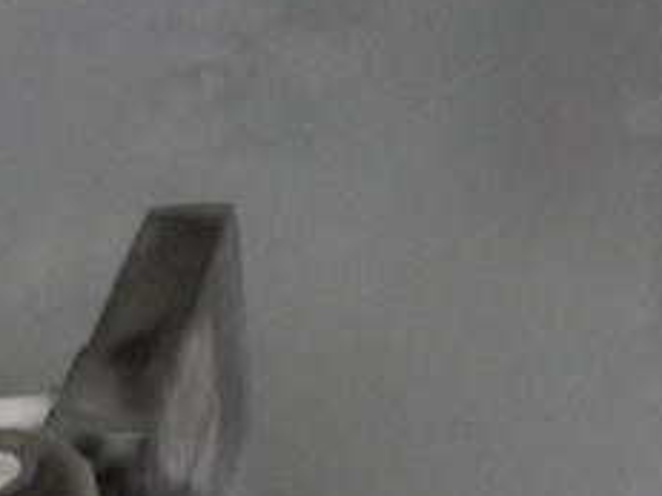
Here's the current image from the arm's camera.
### Of the surface at (x=230, y=437) and the surface at (x=81, y=24), which has the smaller depth?
the surface at (x=230, y=437)

### Length of the straight line joining the surface at (x=477, y=268) and the surface at (x=230, y=437)? Report lengths in metres.
0.097 m

### need distance the surface at (x=505, y=351) to the surface at (x=342, y=465)
Report lengths in metres.
0.024 m

